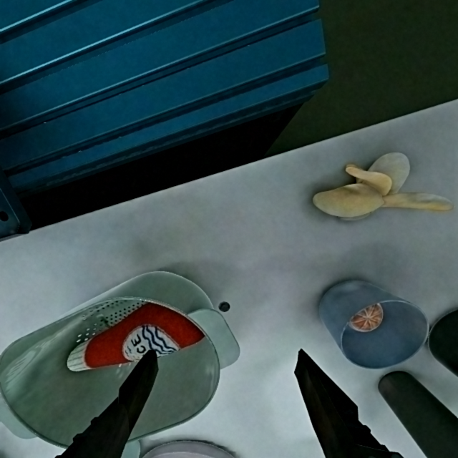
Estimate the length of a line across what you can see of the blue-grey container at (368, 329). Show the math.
Real size ≈ 11.1 cm
Endpoints: (352, 362), (387, 292)
Size in the image = √((387 - 352)² + (362 - 292)²) = 78 px
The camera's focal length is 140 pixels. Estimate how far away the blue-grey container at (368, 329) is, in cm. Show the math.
Depth = focal length · real size / size in the image = 140 · 11.1 / 78 = 19.9 cm
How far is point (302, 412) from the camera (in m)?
0.30
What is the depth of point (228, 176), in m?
0.21
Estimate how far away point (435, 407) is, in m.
0.22
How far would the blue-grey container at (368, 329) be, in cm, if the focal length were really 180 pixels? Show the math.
Depth = focal length · real size / size in the image = 180 · 11.1 / 78 = 25.6 cm
